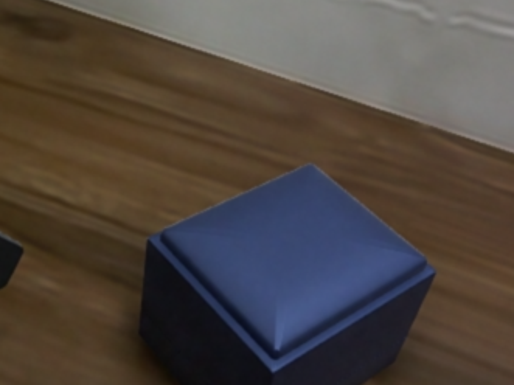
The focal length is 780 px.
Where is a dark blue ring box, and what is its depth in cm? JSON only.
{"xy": [289, 340], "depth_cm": 20.3}
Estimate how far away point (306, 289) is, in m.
0.213
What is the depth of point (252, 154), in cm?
34.2
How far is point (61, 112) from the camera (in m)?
0.347
